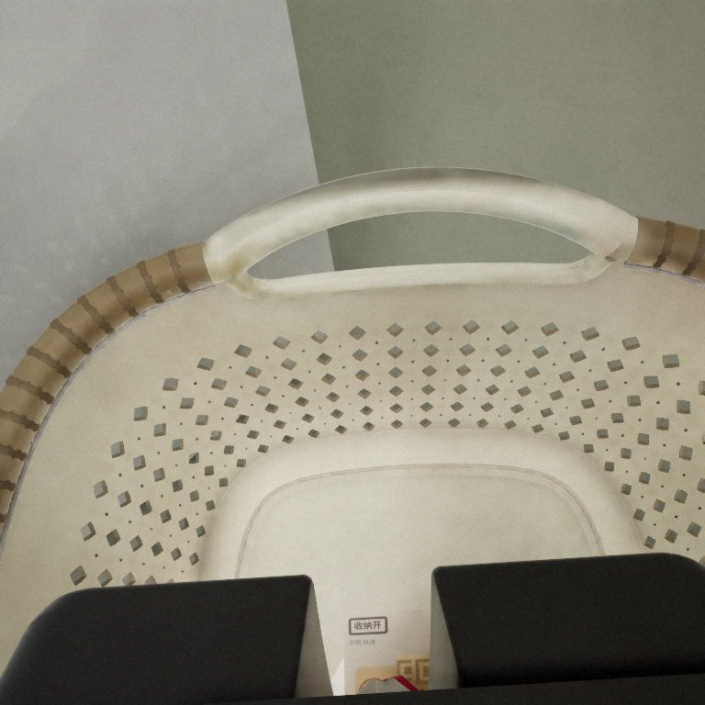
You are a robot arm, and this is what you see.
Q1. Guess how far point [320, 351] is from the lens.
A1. Approximately 24.9 centimeters.

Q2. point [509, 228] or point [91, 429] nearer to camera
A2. Point [91, 429].

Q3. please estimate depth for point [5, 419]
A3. Approximately 17.8 centimeters.

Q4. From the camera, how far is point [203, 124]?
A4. Approximately 21.5 centimeters.

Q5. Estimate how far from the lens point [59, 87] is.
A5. Approximately 17.1 centimeters.

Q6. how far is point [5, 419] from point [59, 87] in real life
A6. Approximately 8.2 centimeters.

